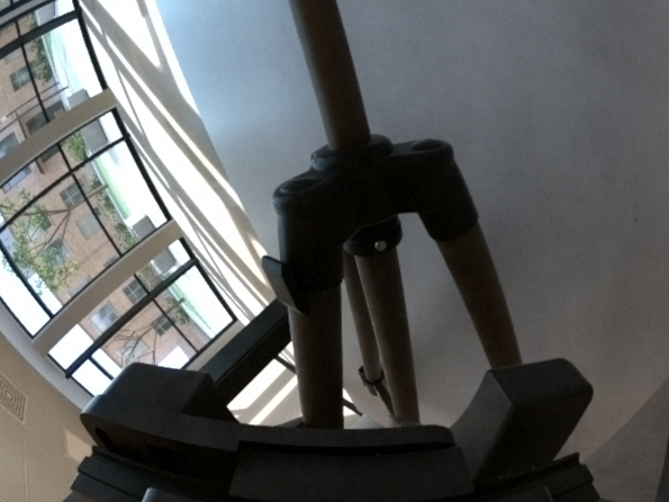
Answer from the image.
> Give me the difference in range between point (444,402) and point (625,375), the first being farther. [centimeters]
About 18.9 centimeters further away.
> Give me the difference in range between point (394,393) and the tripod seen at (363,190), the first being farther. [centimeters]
About 7.7 centimeters further away.
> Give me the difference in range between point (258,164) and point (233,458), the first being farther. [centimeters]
About 23.3 centimeters further away.
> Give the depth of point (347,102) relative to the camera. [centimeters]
Somewhere near 8.8 centimeters.
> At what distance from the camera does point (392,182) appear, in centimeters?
Looks like 9.5 centimeters.
